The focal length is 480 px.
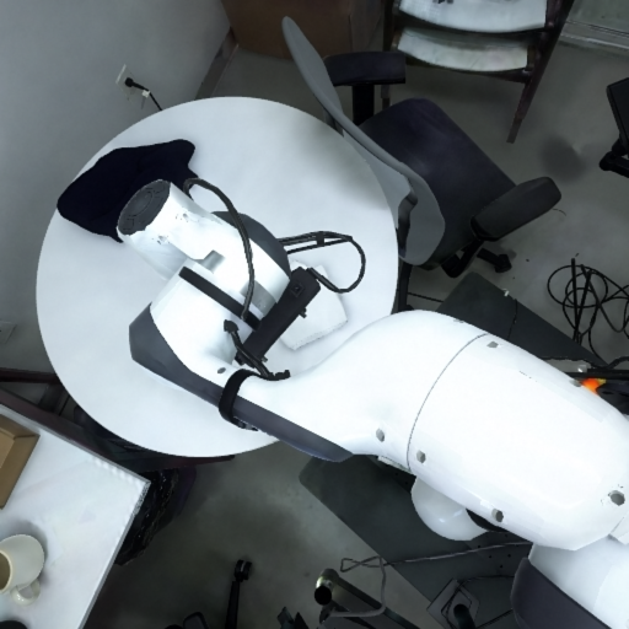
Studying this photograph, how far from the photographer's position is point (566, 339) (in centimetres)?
102.2

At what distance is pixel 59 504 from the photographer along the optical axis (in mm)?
1106

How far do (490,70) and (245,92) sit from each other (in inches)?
42.08

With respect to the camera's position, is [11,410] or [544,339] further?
[11,410]

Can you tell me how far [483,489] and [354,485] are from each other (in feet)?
2.58

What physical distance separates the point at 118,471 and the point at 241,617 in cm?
93.2

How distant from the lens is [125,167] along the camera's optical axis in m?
1.21

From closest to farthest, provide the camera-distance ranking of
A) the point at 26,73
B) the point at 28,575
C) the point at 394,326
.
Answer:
the point at 394,326 → the point at 28,575 → the point at 26,73

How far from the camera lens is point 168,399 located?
1.12 metres

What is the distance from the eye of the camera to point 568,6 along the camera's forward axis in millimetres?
1337

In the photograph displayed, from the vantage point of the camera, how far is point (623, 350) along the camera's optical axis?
1707 mm

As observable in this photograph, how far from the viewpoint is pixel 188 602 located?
1.72m

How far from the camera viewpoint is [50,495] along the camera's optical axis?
1.11 metres

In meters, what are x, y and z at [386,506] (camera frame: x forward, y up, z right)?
(0.998, -0.396, 0.148)

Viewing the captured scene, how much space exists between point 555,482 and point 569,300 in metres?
1.71

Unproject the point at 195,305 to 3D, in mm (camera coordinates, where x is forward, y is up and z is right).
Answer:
(440, 8, -108)

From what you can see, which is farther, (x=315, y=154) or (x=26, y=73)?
(x=26, y=73)
